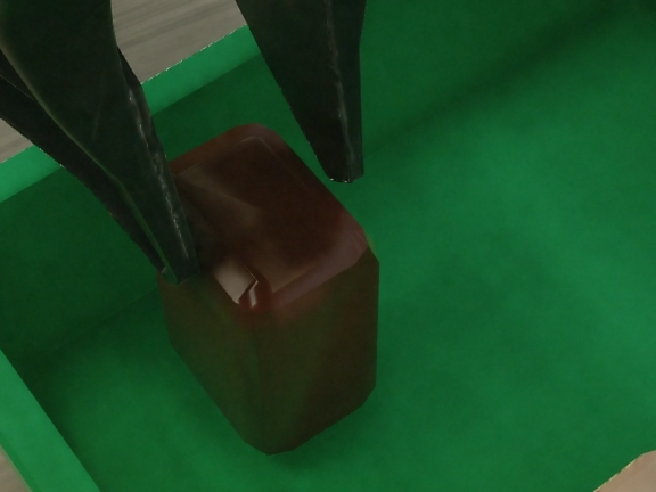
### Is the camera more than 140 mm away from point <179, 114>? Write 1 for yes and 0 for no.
1

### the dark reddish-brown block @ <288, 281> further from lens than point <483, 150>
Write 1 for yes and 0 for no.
0

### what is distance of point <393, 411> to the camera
about 355 mm

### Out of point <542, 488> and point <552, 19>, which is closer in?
point <542, 488>

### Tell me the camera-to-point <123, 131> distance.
about 257 mm

